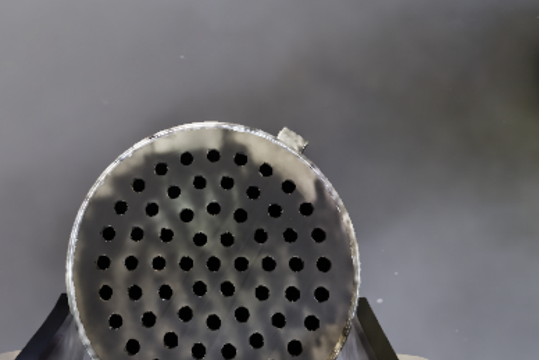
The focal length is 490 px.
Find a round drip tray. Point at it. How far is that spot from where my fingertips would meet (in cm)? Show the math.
Where the fingertips would meet: at (215, 305), depth ≈ 17.1 cm
Round drip tray: at (189, 255), depth ≈ 15.2 cm
Ahead = object depth − fingertip depth = 15.2 − 17.1 = -1.9 cm
Right of the fingertips ≈ -0.8 cm
Down from the fingertips ≈ -2.2 cm
Distance = √(ahead² + right² + down²) = √((-1.9)² + (-0.8)² + (-2.2)²) = 3.0 cm
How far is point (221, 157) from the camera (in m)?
0.16
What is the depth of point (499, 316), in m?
0.22
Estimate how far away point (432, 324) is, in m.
0.22
